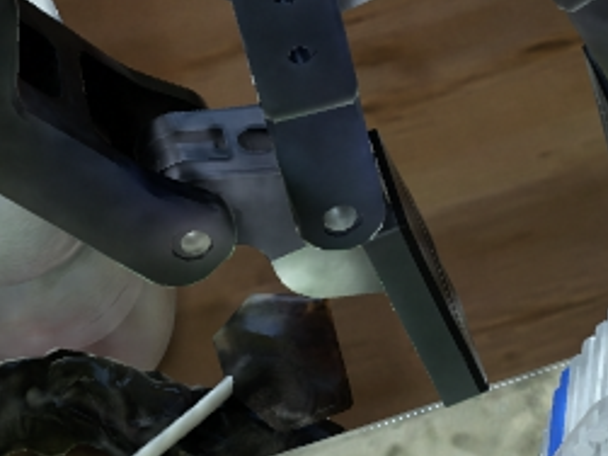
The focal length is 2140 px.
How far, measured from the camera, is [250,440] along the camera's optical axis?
101.4 cm

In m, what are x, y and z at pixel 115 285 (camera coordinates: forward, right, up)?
(1.160, -0.100, -0.031)

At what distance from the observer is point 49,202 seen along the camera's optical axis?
0.870ft

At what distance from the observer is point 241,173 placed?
0.276m

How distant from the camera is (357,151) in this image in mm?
269

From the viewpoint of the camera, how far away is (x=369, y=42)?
137.5 centimetres

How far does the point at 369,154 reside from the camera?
0.270 metres

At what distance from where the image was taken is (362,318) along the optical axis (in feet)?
4.277

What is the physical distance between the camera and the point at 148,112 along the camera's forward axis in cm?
28.8

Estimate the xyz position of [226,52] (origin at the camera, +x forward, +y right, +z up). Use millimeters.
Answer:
(1385, -49, 112)

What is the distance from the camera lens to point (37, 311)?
113.4cm

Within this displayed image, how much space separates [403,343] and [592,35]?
1.036 metres

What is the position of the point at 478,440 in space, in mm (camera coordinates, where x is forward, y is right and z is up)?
(380, 31, -38)
